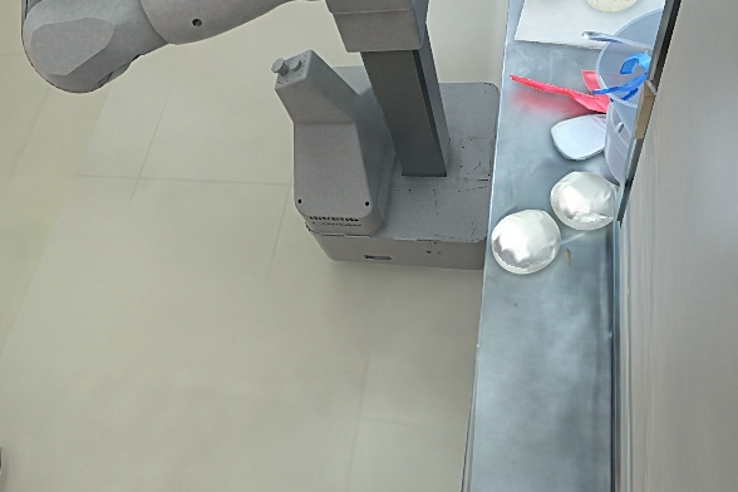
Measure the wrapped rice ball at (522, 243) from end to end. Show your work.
Physical size ≈ 9.7 cm
Endpoints: (493, 253), (559, 231)
Apparent size = √((559 − 493)² + (253 − 231)²) = 70 px
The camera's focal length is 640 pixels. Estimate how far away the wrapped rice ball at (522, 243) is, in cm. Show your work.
Depth = focal length × physical size ÷ apparent size = 640 × 9.7 ÷ 70 = 88.7 cm
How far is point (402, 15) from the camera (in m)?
1.176
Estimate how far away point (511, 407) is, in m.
0.852
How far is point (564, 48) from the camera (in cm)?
109.4
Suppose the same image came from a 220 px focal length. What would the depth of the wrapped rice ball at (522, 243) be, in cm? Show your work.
Depth = focal length × physical size ÷ apparent size = 220 × 9.7 ÷ 70 = 30.5 cm
